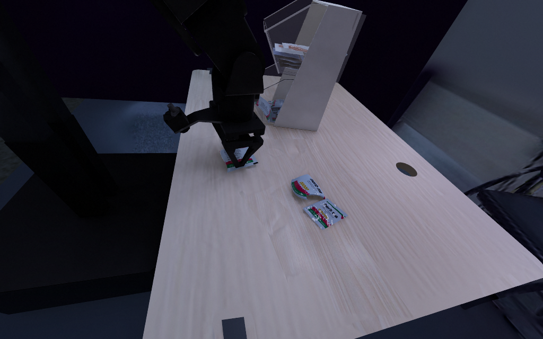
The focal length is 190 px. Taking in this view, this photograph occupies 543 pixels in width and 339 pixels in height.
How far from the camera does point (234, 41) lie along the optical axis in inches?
8.56

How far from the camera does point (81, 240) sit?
0.660m

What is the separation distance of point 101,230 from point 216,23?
83.8cm

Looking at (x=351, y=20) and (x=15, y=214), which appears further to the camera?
(x=15, y=214)

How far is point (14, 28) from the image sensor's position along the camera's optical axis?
431 mm

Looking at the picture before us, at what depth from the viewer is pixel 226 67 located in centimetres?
23.3

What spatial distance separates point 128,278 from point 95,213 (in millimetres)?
283

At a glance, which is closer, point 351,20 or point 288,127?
point 351,20

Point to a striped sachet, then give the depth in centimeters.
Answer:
[327, 216], 31.7 centimeters

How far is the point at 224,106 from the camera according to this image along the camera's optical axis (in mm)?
282

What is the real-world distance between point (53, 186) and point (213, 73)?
697mm

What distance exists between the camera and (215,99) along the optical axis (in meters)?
0.278

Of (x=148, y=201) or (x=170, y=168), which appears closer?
(x=148, y=201)

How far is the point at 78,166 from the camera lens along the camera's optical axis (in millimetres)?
607

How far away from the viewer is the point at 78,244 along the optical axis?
2.130 ft

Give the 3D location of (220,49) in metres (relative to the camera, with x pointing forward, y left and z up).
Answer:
(0.217, 0.058, 0.137)

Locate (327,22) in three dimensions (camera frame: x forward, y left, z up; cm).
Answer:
(35.0, -10.3, 27.0)

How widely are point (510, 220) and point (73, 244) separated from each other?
1689mm
